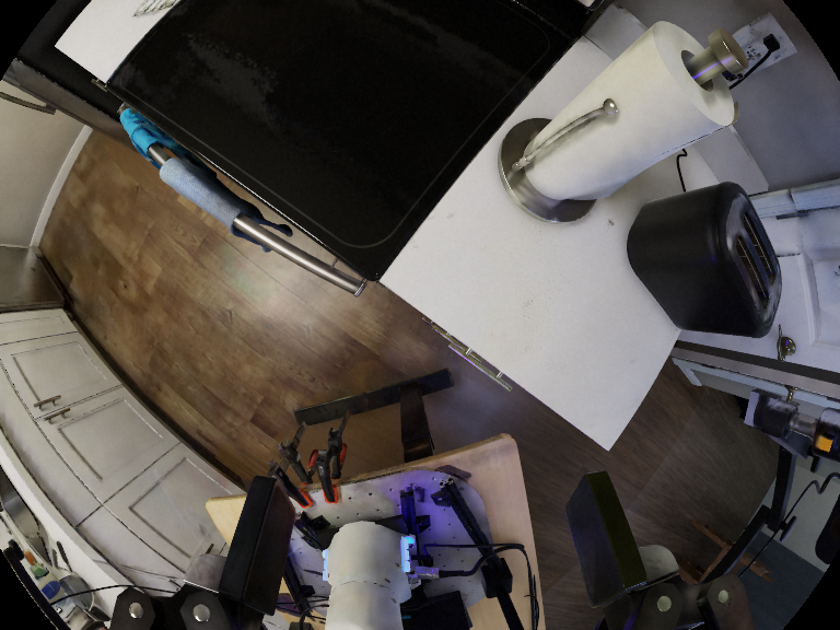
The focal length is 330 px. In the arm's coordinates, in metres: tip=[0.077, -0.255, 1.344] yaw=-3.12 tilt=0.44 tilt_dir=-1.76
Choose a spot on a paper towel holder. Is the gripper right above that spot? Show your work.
Paper towel holder: at (520, 188)
Going straight down, the gripper lands at: (391, 303)
Gap right in the image ~ 0.165 m
Gap up in the image ~ 0.196 m
Image right, in the arm's axes = (cos(yaw), sin(yaw)) = (cos(-3.12), sin(-3.12)) = (-1.000, -0.022)
Image up, in the arm's axes = (-sin(yaw), cos(yaw)) = (0.022, -1.000)
Move = gap right * image right + gap up * image up = 0.165 * (-1.000, -0.022) + 0.196 * (0.022, -1.000) = (-0.161, -0.200) m
New position = tip + move = (0.077, -0.255) + (-0.161, -0.200) = (-0.084, -0.455) m
Distance to move = sqrt((-0.161)**2 + (-0.200)**2) = 0.257 m
Lined up (within 0.02 m)? 0.257 >= 0.02, so no
